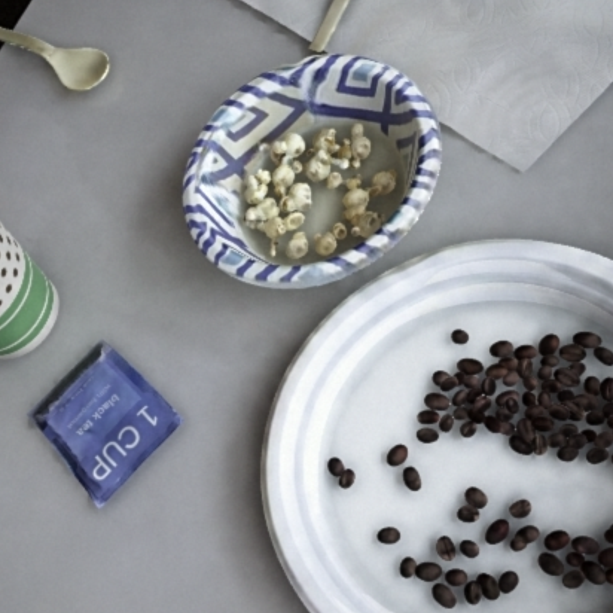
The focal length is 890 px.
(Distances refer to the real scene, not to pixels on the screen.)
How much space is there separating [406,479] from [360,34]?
29.3cm

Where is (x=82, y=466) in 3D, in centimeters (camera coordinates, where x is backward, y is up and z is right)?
(-49.0, -8.9, -12.4)

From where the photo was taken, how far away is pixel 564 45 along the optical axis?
522 mm

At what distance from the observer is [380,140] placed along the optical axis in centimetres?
53.2

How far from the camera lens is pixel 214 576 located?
0.447 meters

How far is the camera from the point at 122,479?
483 mm

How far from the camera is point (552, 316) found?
45.2cm

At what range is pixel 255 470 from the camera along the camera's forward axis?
0.466 m

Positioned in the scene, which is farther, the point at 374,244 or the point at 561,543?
the point at 374,244

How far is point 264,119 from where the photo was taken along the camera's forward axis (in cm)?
54.4

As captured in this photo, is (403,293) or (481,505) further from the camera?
(403,293)

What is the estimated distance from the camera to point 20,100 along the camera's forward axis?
0.652 meters

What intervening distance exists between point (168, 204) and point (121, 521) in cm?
20.1

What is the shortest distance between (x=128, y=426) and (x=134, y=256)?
4.55 inches

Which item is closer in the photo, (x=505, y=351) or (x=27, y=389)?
(x=505, y=351)

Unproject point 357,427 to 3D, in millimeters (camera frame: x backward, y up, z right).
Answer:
(-456, -62, 26)

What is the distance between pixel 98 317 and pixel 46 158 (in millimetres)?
142
